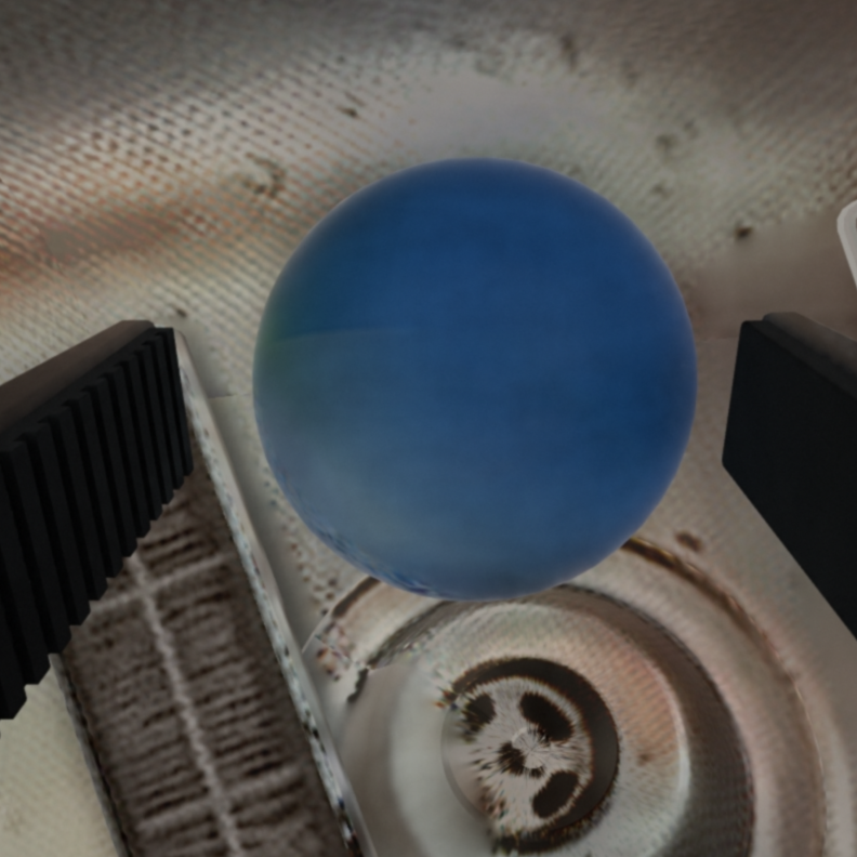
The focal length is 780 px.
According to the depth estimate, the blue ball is 94 mm from the camera.
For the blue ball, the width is 62 mm.
